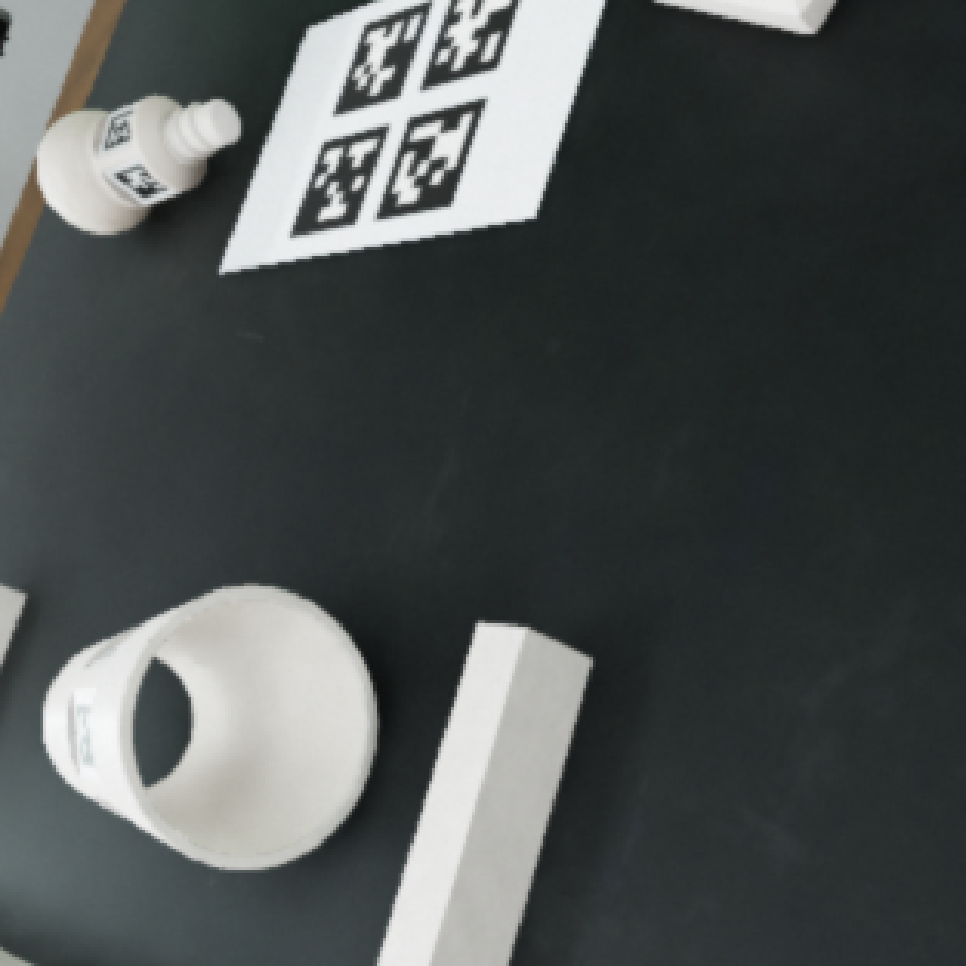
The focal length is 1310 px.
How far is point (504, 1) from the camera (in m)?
0.524
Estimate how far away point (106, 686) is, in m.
0.392
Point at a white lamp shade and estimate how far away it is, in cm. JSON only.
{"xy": [273, 708], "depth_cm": 45.9}
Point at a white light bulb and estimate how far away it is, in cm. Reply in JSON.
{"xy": [131, 171], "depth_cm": 63.1}
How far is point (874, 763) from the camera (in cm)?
31.2
